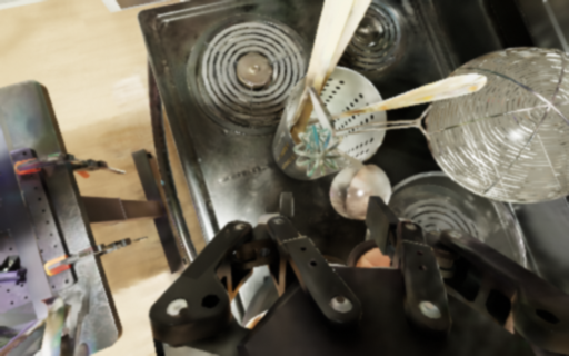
viewer distance to the surface at (567, 20): 12.7 in
depth at the grey utensil near (321, 107): 8.2 in
measured depth of the wooden utensil near (458, 87): 8.5 in
depth margin the surface at (105, 28) over the whisk near (316, 135): 44.4 in
the oven door handle near (188, 239) observed depth: 19.0 in
